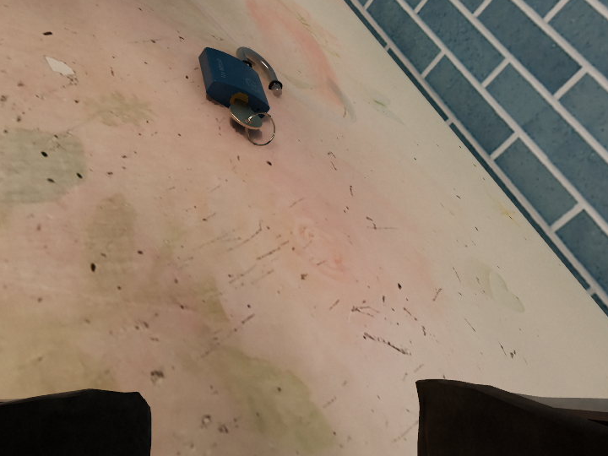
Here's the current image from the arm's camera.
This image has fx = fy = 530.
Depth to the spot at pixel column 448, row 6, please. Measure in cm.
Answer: It's roughly 55.3 centimetres from the lens.
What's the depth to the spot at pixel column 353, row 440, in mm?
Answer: Depth: 195 millimetres.
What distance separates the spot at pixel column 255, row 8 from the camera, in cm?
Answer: I'd say 43.0 centimetres.
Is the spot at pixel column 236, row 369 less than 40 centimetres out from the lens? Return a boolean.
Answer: true
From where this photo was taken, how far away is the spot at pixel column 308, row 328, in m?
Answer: Looks like 0.220 metres.
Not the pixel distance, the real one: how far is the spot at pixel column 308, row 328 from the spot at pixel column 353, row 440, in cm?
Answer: It comes to 4.6 centimetres.
